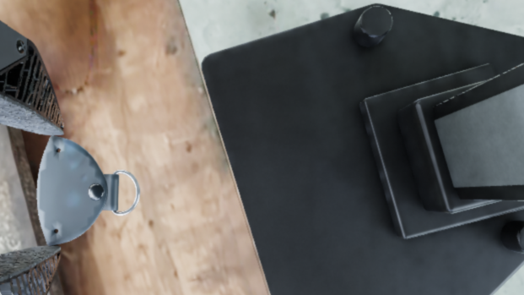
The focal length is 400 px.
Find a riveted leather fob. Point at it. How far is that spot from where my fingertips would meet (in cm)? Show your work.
Where the fingertips would meet: at (56, 190), depth ≈ 19.8 cm
Riveted leather fob: at (58, 190), depth ≈ 19.1 cm
Ahead = object depth - fingertip depth = 19.1 - 19.8 = -0.7 cm
Right of the fingertips ≈ 0.4 cm
Down from the fingertips ≈ 0.0 cm
Total distance = √(ahead² + right² + down²) = √((-0.7)² + 0.4² + 0.0²) = 0.8 cm
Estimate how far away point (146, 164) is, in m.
0.237
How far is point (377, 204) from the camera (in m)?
0.701
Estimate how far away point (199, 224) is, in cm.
23.4
